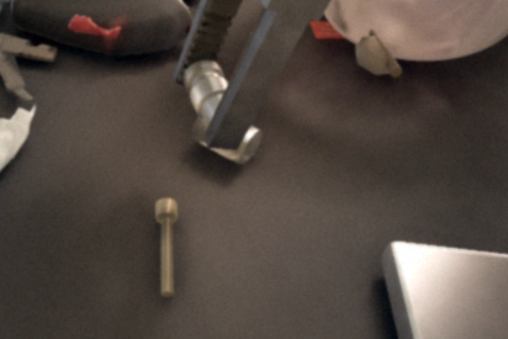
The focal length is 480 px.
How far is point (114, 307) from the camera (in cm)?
17.7
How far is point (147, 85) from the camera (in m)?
0.271
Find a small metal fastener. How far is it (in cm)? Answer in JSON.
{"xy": [167, 222], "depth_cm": 19.5}
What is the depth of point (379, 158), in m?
0.236
